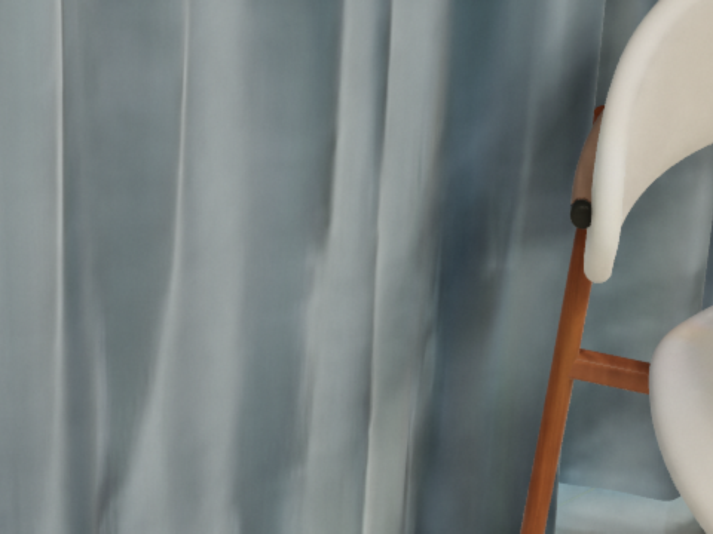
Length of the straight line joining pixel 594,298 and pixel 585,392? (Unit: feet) 0.4
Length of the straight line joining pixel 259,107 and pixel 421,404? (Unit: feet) 1.8
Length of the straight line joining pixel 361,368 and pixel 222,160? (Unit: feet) 1.1
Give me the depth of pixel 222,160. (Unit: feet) 10.4
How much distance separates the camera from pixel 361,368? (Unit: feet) 11.2
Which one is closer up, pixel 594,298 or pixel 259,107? pixel 259,107
